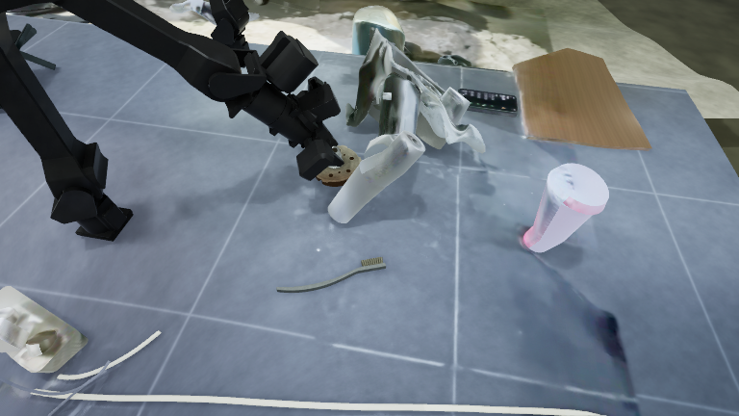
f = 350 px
[request] camera to the small brush near (371, 263) distance pls
[reply] Around 565 millimeters
[request] The pink cup near (552, 226) — depth?
[reply] Around 521 millimeters
[request] How far apart, point to point, are pixel (578, 413) and pixel (220, 78)?
[reply] Around 629 millimeters
[request] From the camera, how far is the grey engine case near (410, 100)?
[reply] Around 613 millimeters
[request] Estimate the distance from the camera to the off-white block near (48, 335).
[reply] Around 455 millimeters
[request] which of pixel (737, 157) and the brown wooden board near (593, 106) does the camera see from farther away
[reply] Pixel (737, 157)
